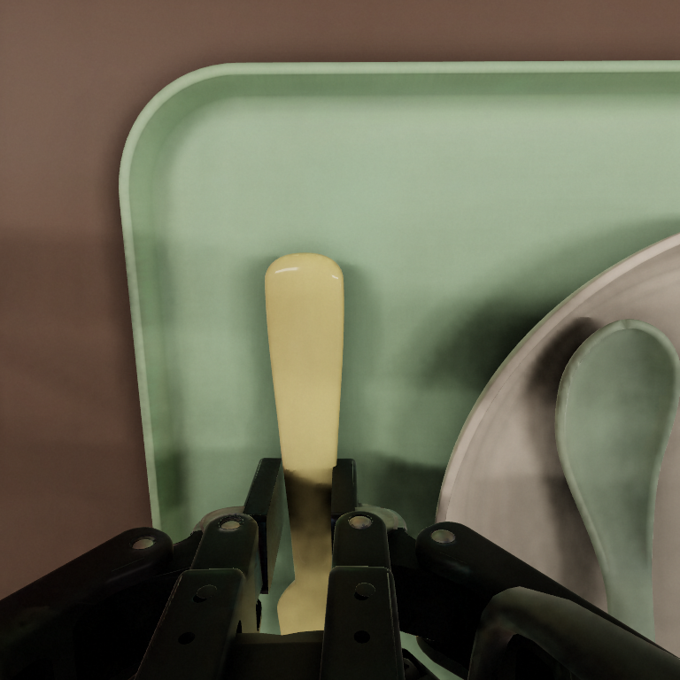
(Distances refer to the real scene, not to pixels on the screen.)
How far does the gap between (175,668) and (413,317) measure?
0.115 metres

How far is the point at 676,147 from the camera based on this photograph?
0.152 meters

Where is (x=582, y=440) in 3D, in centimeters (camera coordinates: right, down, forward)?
(7.7, 3.2, 16.1)

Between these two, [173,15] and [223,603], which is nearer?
[223,603]

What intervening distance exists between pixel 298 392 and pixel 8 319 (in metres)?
0.100

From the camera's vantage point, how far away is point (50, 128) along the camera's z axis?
0.497 ft

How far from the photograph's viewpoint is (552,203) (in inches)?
6.09

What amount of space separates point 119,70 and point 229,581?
0.143m

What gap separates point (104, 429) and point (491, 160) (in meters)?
0.154

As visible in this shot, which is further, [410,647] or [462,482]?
[410,647]

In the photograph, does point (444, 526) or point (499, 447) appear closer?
point (444, 526)

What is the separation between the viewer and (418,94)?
0.145 meters

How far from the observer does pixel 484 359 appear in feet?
0.541

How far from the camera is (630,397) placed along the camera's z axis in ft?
0.515

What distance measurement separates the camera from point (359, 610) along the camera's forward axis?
0.083 metres

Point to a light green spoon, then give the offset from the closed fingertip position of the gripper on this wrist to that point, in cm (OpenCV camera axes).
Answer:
(640,379), offset (10.1, -3.6, -0.8)

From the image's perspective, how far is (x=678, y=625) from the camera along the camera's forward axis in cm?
18.1

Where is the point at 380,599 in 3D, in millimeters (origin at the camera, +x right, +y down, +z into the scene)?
(7, 44, 85)
